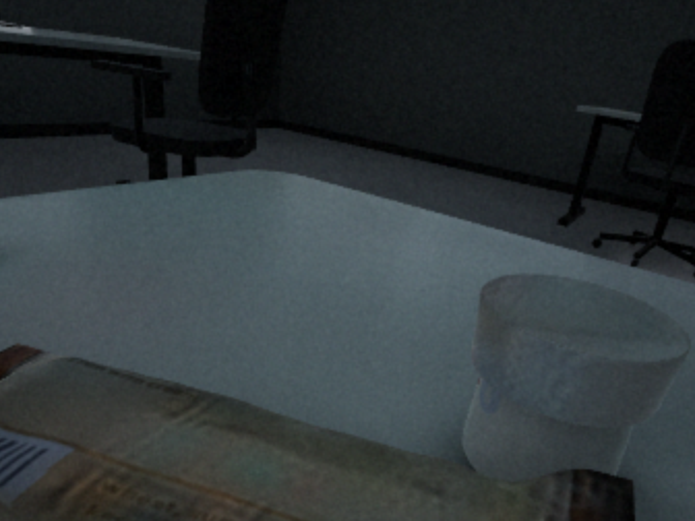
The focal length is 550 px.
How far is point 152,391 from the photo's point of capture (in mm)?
138

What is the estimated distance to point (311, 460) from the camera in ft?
0.386

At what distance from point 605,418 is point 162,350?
16.2 centimetres

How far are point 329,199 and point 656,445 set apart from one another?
347mm

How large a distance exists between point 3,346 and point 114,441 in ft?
0.393

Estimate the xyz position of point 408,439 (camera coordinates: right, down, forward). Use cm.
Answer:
(2.1, 6.0, 17.8)

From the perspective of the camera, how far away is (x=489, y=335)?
14.9 cm

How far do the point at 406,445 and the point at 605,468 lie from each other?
61mm

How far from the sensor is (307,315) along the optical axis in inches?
10.36

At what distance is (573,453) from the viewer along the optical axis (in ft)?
0.469

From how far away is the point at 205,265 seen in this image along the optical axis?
0.310 m

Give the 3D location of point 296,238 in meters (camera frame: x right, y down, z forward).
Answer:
(-0.032, -0.012, 0.373)

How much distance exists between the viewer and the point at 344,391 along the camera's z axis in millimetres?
203

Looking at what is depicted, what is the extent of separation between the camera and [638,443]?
0.187 m

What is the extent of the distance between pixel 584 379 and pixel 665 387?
2.6 centimetres

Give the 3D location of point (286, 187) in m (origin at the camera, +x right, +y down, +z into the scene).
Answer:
(-0.051, -0.061, 0.512)

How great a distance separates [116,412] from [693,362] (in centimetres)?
25.9

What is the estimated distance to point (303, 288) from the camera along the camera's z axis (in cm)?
29.4
